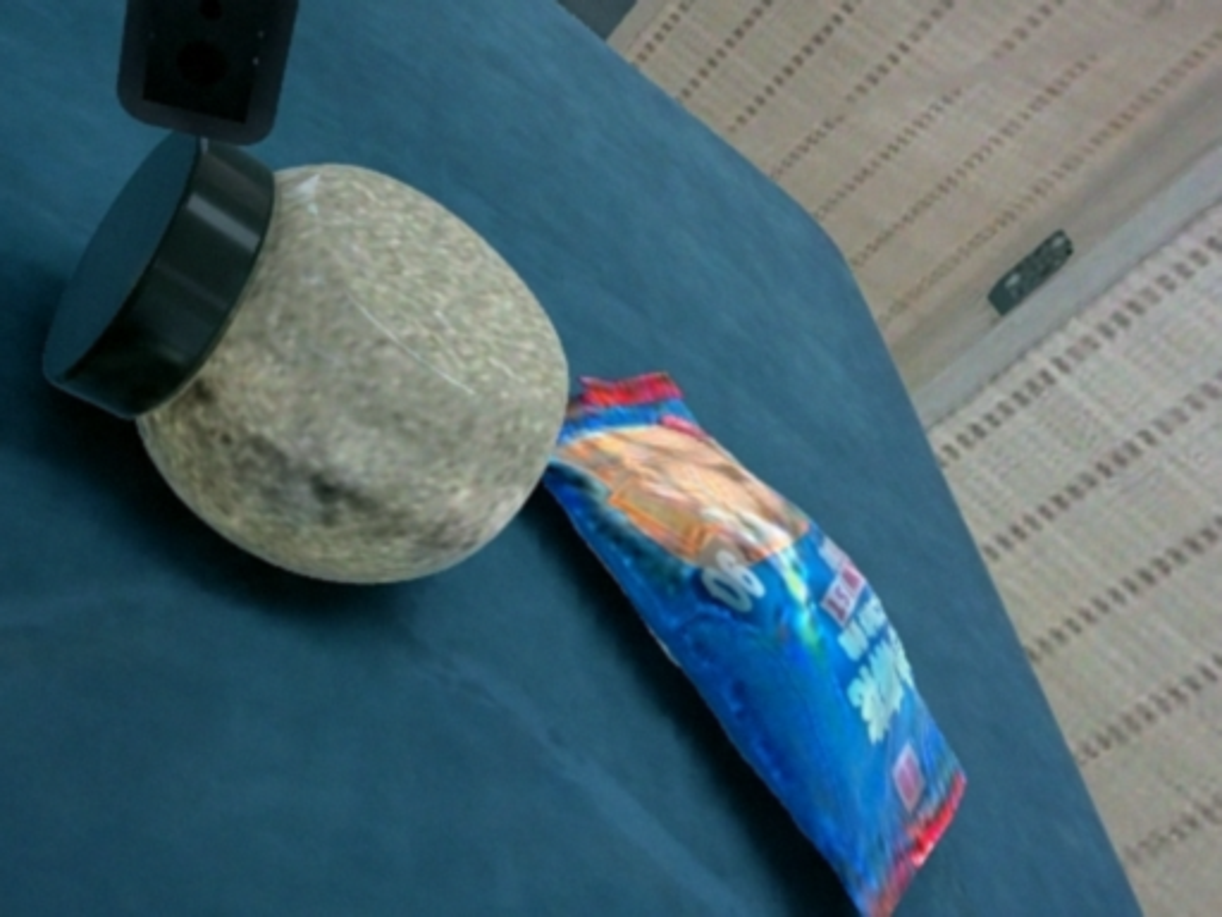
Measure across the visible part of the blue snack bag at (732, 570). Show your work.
Physical span ≈ 17.6 cm
Edges: (590, 377), (934, 845)
Span in the image = sqrt((934 - 590)^2 + (845 - 377)^2) = 581 px
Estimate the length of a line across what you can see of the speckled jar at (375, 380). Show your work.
Physical span ≈ 8.9 cm
Edges: (273, 563), (465, 223)
Span in the image = sqrt((465 - 273)^2 + (563 - 223)^2) = 390 px
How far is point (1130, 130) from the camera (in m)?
0.858
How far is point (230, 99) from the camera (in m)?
0.192
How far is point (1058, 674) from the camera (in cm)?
82.6
